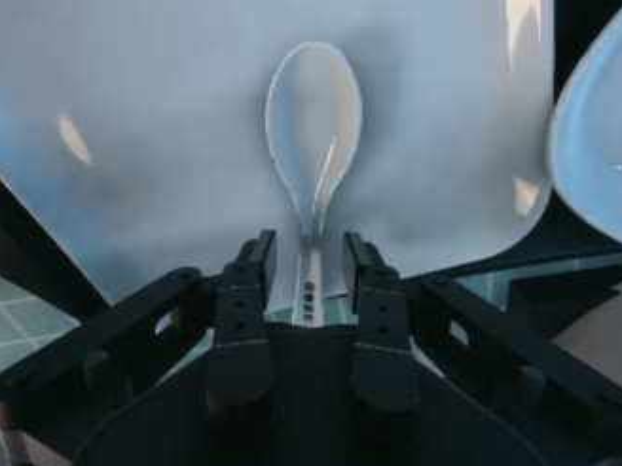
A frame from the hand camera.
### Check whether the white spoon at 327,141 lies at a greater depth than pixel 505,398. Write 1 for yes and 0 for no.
1

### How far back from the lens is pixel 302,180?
159 millimetres

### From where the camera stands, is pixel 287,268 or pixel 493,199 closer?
pixel 493,199

